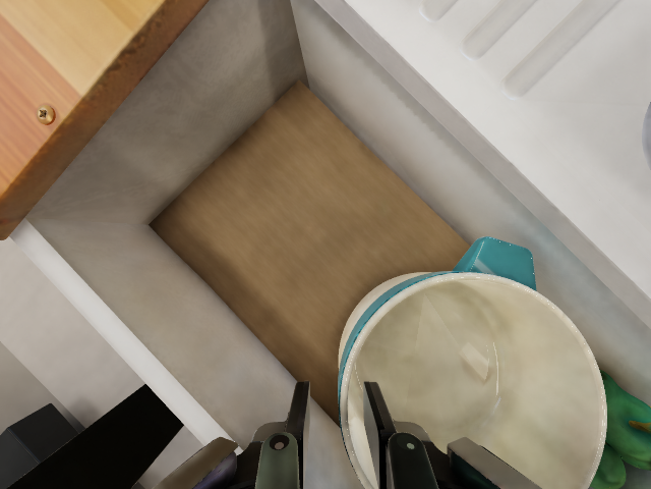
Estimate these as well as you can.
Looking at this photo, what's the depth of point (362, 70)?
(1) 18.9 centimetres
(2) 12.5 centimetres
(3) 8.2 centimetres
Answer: 2
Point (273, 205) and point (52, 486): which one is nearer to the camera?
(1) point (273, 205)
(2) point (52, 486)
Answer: 1
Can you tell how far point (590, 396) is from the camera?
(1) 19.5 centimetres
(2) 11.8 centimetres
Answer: 2
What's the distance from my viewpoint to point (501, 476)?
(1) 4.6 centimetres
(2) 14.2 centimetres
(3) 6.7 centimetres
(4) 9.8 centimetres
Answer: 3
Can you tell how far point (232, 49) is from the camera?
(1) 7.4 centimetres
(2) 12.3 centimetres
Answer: 2
